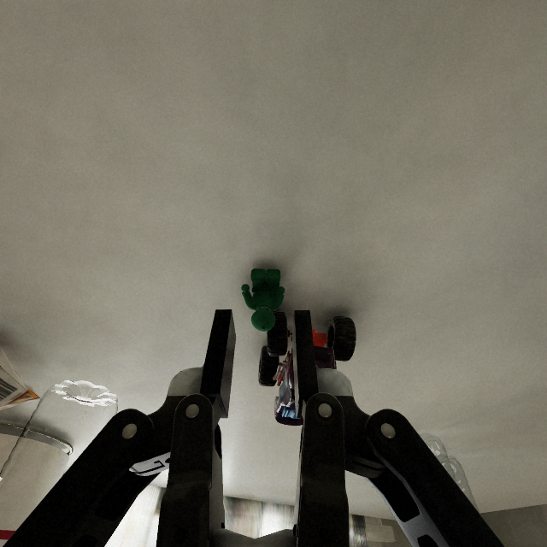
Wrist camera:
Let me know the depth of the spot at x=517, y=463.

It's roughly 0.411 m from the lens.

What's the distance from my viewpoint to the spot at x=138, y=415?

That's 0.091 m.

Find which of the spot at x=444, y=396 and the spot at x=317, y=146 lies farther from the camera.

I'd go with the spot at x=444, y=396.

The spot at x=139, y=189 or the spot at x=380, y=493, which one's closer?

It looks like the spot at x=380, y=493 is nearer.

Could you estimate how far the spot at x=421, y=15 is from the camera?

Depth: 0.091 m.

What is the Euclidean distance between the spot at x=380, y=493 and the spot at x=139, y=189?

Estimated: 0.150 m.

